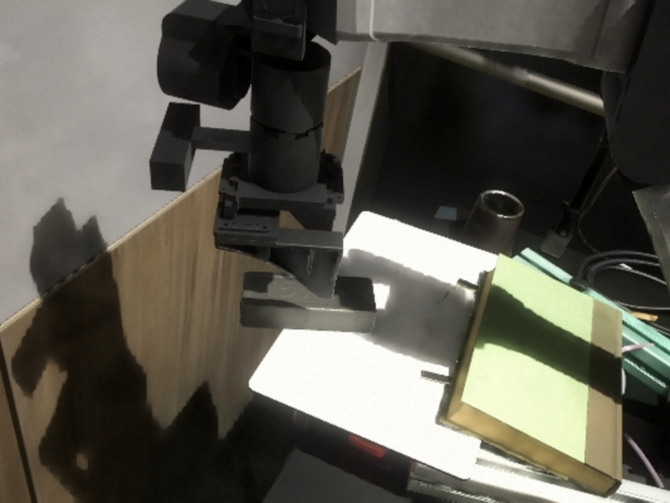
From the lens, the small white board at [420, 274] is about 0.71 meters away.
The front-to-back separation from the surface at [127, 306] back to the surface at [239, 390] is 0.63 meters.
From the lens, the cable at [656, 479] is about 0.57 meters away.
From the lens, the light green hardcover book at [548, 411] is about 0.55 meters away.
